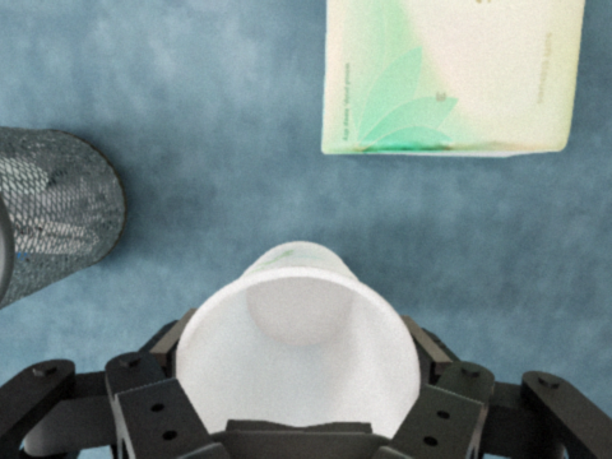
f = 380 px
1. What's the distance to the black mesh pen holder near x=63, y=149 from the camera position?
About 19.1 centimetres
2. If I drew a straight line from the point at x=390, y=26 to the black mesh pen holder near x=63, y=149, how long would it be?
About 16.3 centimetres
3. Which of the point at x=610, y=432 and the point at x=378, y=110 is the camera farther from?
The point at x=378, y=110
4. In this picture, how far from the camera is the point at x=8, y=450?
About 7.5 centimetres
5. Tell me the distance between the camera and the point at x=342, y=124.
About 15.4 centimetres
6. Work out how far the point at x=500, y=51 is from the camera's viewpoint.
About 14.5 centimetres
7. Distance, the point at x=528, y=13 to the point at x=8, y=450?
About 19.9 centimetres
8. I want to know how far the point at x=390, y=26 is from the camera.
About 14.5 centimetres
